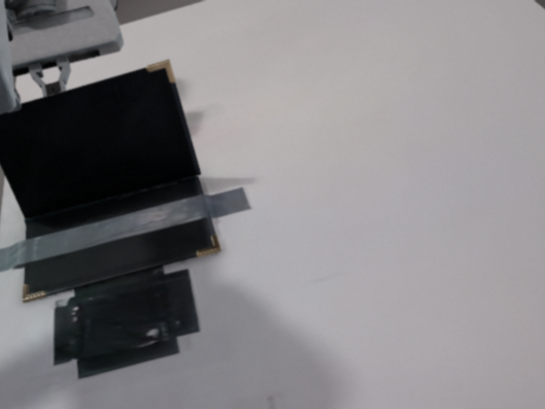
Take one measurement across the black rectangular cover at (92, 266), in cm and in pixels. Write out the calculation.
True size ≈ 23.0 cm
Edge pixels: (22, 290), (213, 226)
Size in pixels = sqrt((213 - 22)^2 + (290 - 226)^2) = 201 px
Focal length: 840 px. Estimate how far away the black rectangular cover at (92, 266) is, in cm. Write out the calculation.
Distance = focal length * true size / size in pixels = 840 * 23.0 / 201 = 96.1 cm
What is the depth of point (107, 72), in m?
1.358
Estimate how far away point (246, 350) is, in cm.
79.9
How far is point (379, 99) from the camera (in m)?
1.081
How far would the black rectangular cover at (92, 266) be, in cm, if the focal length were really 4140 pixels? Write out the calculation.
Distance = focal length * true size / size in pixels = 4140 * 23.0 / 201 = 473.7 cm
